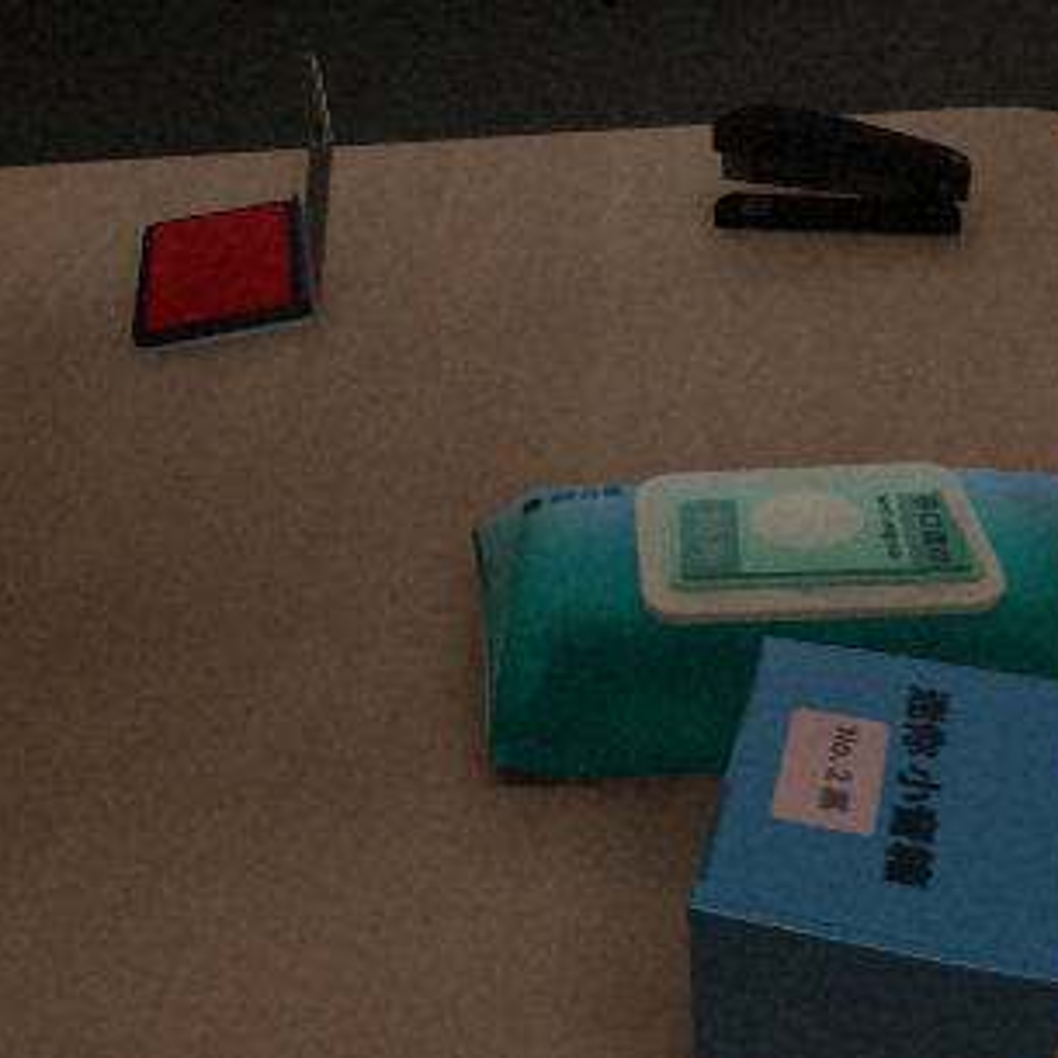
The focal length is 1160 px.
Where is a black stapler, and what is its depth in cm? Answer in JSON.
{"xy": [900, 168], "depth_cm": 54.7}
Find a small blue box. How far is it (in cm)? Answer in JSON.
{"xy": [841, 796], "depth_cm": 22.6}
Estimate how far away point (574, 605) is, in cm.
32.6
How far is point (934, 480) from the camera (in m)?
0.347
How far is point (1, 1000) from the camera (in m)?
0.299
